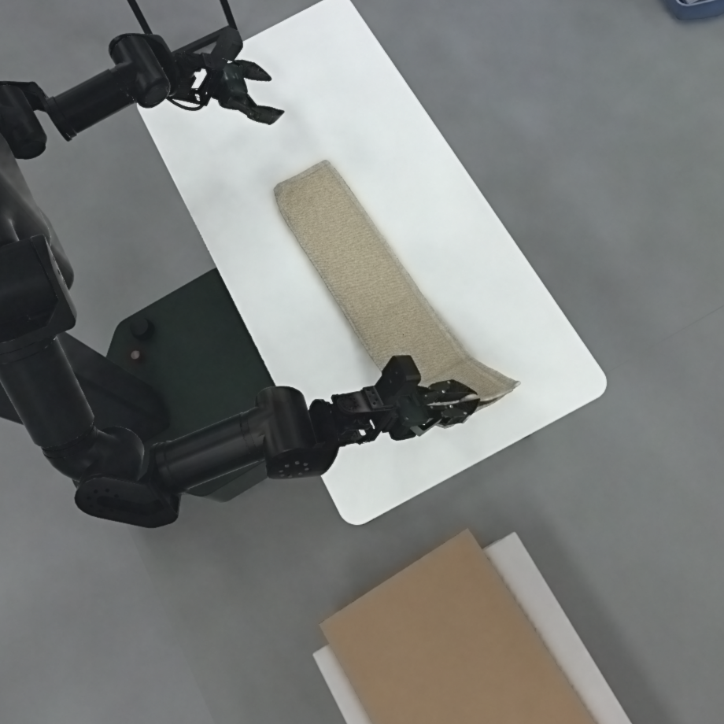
which of the brown board located at [500, 699] and point [253, 509] does the camera see from farther away
=> Point [253, 509]
What's the distance between point [367, 566] and the brown board located at [500, 699]?
=> 0.61 m
What's the 3D distance point [253, 509] to point [654, 156]?
=> 1.83 m
